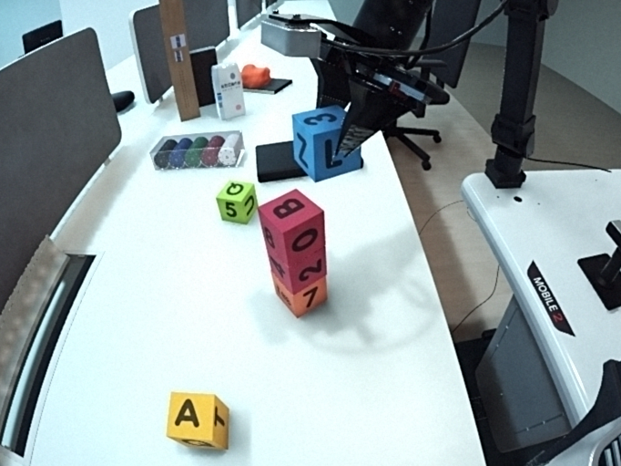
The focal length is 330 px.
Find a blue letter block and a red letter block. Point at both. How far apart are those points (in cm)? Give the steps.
Blue letter block: pixel (326, 124), depth ≈ 29.0 cm
Red letter block: pixel (296, 230), depth ≈ 31.7 cm
Offset across the image ≈ 10.0 cm
Depth offset = 31.7 − 29.0 = 2.7 cm
Total distance = √(offset across the image² + depth offset²) = √(10.0² + 2.7²) = 10.4 cm
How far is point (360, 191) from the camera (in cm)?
60.9
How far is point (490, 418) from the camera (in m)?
0.768
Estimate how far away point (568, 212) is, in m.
0.570
